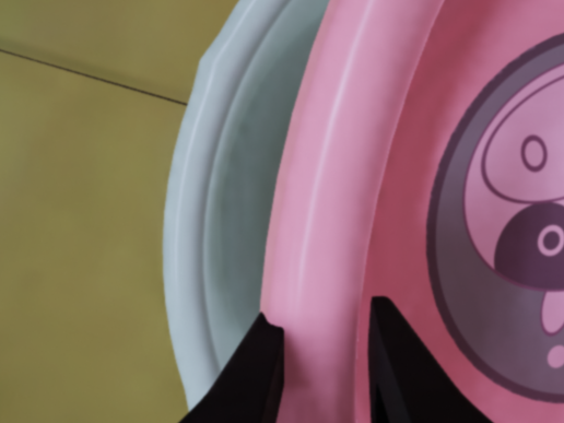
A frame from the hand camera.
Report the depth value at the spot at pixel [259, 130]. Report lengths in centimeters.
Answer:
33.1 cm
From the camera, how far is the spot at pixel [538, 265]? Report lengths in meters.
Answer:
0.237 m
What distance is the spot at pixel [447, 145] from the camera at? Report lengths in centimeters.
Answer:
22.0 cm
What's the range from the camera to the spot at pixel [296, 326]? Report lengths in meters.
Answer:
0.091 m
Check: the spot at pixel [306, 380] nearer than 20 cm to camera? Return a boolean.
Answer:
true
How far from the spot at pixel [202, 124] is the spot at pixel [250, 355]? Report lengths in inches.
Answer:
5.7 in
